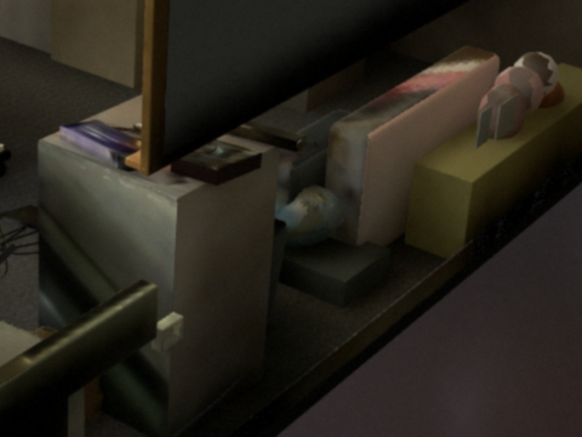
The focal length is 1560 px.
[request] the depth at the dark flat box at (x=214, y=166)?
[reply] It's roughly 3.6 metres from the lens.
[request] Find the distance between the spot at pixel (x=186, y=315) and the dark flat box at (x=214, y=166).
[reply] My estimate is 0.4 metres.
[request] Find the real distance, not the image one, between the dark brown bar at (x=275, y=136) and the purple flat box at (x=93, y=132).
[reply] My estimate is 0.4 metres.
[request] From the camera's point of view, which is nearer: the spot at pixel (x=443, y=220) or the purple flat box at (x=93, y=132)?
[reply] The closer one is the purple flat box at (x=93, y=132).
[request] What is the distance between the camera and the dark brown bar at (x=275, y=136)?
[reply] 3.8 metres, roughly.
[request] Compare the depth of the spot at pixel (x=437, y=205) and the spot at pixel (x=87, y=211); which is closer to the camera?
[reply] It looks like the spot at pixel (x=87, y=211) is nearer.
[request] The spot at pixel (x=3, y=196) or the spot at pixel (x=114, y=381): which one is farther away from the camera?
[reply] The spot at pixel (x=3, y=196) is further.
